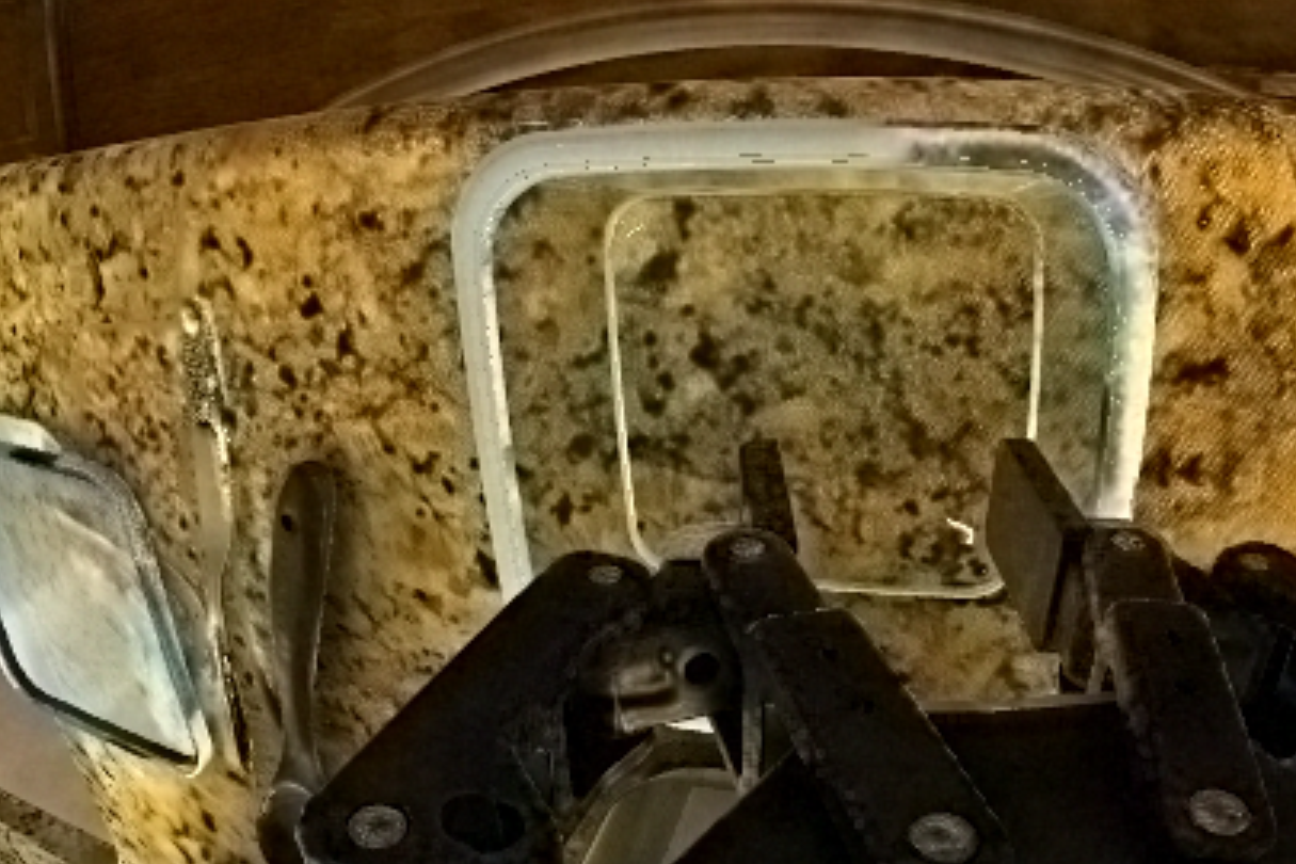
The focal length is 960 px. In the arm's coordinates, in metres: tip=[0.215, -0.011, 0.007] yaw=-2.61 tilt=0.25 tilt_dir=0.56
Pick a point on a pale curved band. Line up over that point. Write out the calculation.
Pale curved band: at (609, 40)
Where the gripper would land: (914, 342)
Offset right in the image ≈ -0.125 m
Offset up in the image ≈ 0.075 m
Image right, in the arm's axes = (cos(yaw), sin(yaw)) = (cos(-2.61), sin(-2.61)) = (-0.862, -0.507)
Image up, in the arm's axes = (-sin(yaw), cos(yaw)) = (0.507, -0.862)
Move = offset right · image right + offset up · image up = -0.125 · (-0.862, -0.507) + 0.075 · (0.507, -0.862) = (0.146, -0.001) m
Goal = tip + move = (0.215, -0.011) + (0.146, -0.001) = (0.361, -0.012) m
Distance to move = √(0.146² + (-0.001)²) = 0.146 m
Lined up already (within 0.02 m)? 0.146 ≥ 0.02, so no
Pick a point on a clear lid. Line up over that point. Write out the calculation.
Clear lid: at (43, 561)
Where the gripper would land: (914, 342)
Offset right in the image ≈ -0.401 m
Offset up in the image ≈ -0.149 m
Image right, in the arm's axes = (cos(yaw), sin(yaw)) = (cos(-2.61), sin(-2.61)) = (-0.862, -0.507)
Image up, in the arm's axes = (-sin(yaw), cos(yaw)) = (0.507, -0.862)
Move = offset right · image right + offset up · image up = -0.401 · (-0.862, -0.507) + (-0.149) · (0.507, -0.862) = (0.270, 0.332) m
Goal = tip + move = (0.215, -0.011) + (0.270, 0.332) = (0.485, 0.321) m
Distance to move = √(0.270² + 0.332²) = 0.428 m
Lined up already (within 0.02 m)? 0.428 ≥ 0.02, so no
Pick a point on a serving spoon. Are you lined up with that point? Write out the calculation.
Serving spoon: at (302, 532)
Where the gripper would land: (914, 342)
Offset right in the image ≈ -0.202 m
Offset up in the image ≈ -0.087 m
Image right, in the arm's axes = (cos(yaw), sin(yaw)) = (cos(-2.61), sin(-2.61)) = (-0.862, -0.507)
Image up, in the arm's axes = (-sin(yaw), cos(yaw)) = (0.507, -0.862)
Move = offset right · image right + offset up · image up = -0.202 · (-0.862, -0.507) + (-0.087) · (0.507, -0.862) = (0.130, 0.177) m
Goal = tip + move = (0.215, -0.011) + (0.130, 0.177) = (0.345, 0.166) m
Distance to move = √(0.130² + 0.177²) = 0.220 m
Lined up (within 0.02 m)? 0.220 ≥ 0.02, so no
